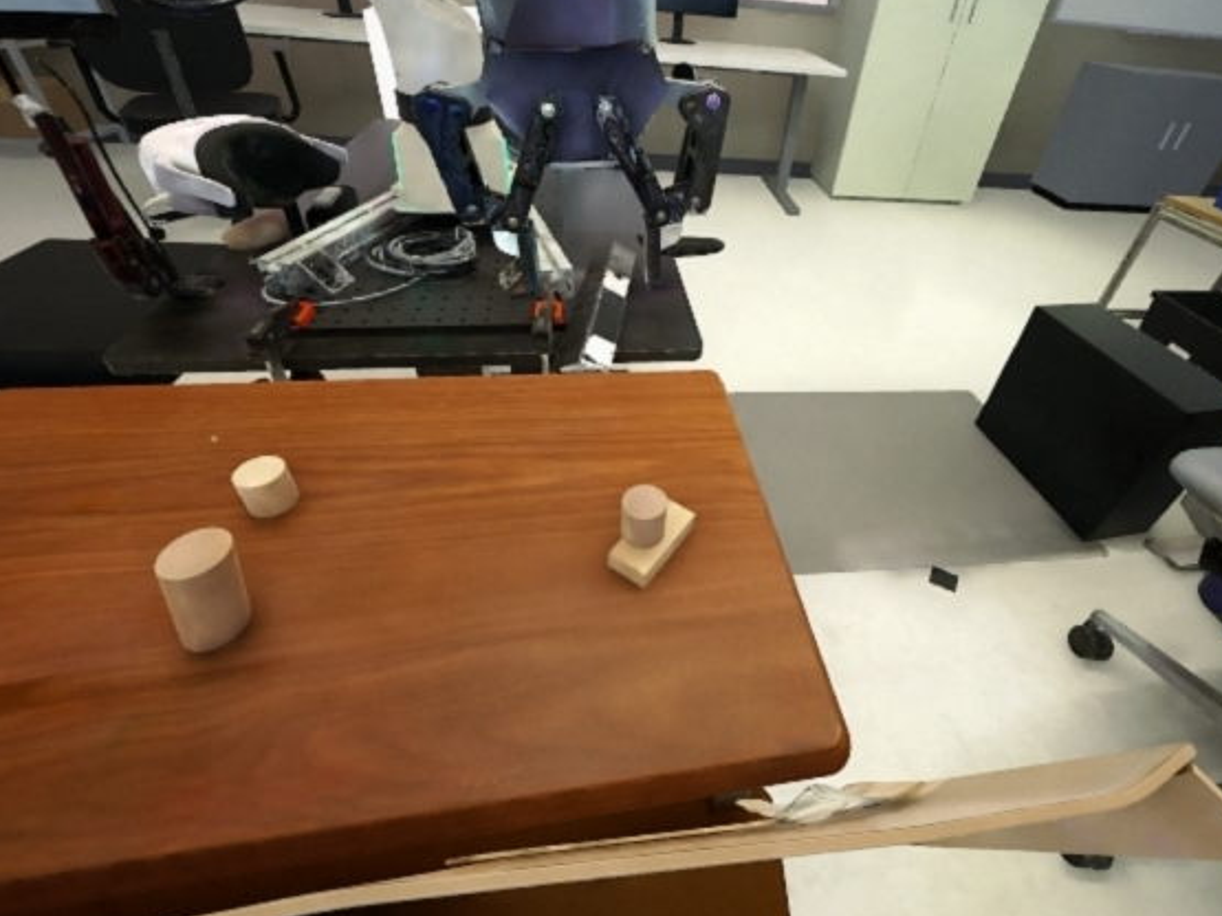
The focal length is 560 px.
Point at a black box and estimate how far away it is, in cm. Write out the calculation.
Location: (1110, 448)
Opposite edges: (1052, 506), (1156, 341)
Size in pixels = sqrt((1156 - 1052)^2 + (506 - 341)^2) = 195 px
Physical size ≈ 47.2 cm
Distance from the camera = focal length * physical size / size in pixels = 560 * 47.2 / 195 = 135.5 cm
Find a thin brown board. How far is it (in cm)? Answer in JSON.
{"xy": [1174, 813], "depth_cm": 16.1}
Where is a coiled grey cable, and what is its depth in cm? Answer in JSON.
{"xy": [430, 267], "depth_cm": 68.7}
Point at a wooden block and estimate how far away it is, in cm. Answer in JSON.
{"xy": [648, 564], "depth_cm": 35.2}
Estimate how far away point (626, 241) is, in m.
0.88
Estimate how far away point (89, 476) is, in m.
0.39
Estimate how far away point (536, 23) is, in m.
0.21
